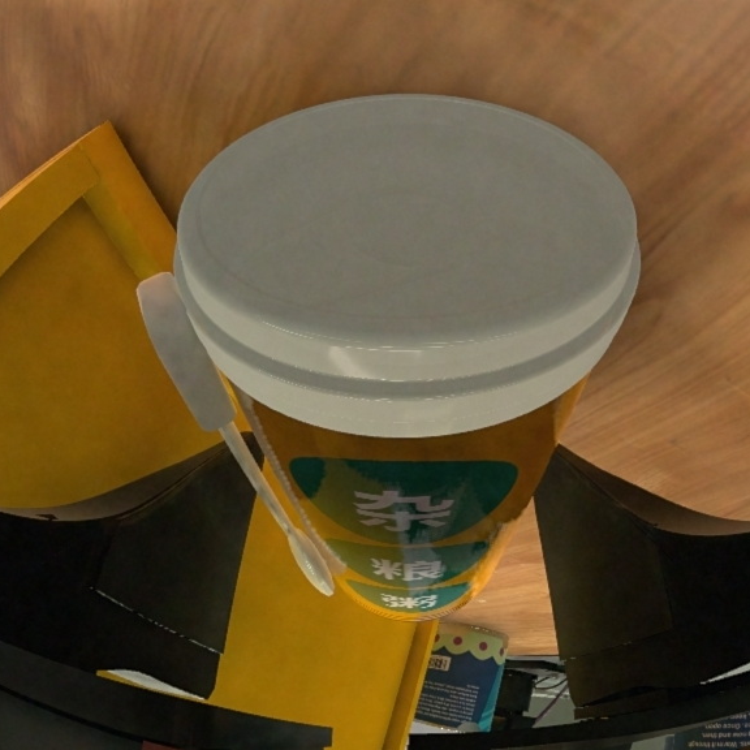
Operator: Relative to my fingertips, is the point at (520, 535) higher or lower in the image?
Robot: lower
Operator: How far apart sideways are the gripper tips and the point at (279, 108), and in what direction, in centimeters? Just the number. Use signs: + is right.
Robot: -2.1
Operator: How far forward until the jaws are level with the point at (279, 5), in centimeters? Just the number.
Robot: 2.4
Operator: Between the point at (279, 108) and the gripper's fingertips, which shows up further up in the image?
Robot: the point at (279, 108)
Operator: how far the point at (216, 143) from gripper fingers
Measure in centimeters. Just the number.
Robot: 8.9
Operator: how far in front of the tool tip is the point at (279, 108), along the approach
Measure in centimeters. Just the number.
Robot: 2.6
